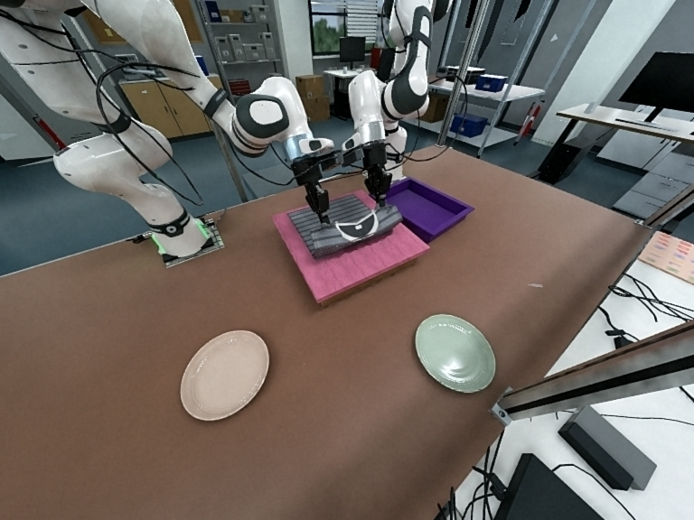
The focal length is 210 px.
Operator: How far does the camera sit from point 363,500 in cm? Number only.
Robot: 39.6
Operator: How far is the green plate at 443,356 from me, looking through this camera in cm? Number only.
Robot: 56.6
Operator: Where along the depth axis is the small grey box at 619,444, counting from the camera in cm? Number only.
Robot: 43.9
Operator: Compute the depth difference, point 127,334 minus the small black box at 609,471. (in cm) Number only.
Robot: 20.1
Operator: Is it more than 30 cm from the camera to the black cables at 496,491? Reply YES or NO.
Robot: YES.
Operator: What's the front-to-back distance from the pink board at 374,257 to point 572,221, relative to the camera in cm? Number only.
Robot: 27.8
